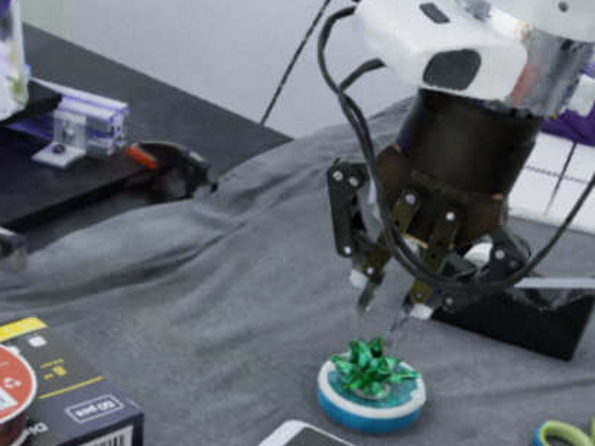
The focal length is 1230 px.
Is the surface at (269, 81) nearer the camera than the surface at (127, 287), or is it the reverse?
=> surface at (127, 287)
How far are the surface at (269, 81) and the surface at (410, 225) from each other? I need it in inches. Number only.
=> 44.7
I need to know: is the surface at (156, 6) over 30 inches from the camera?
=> Yes
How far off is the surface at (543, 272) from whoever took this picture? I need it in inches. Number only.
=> 43.3
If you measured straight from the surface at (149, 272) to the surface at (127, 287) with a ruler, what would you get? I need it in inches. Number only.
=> 1.1
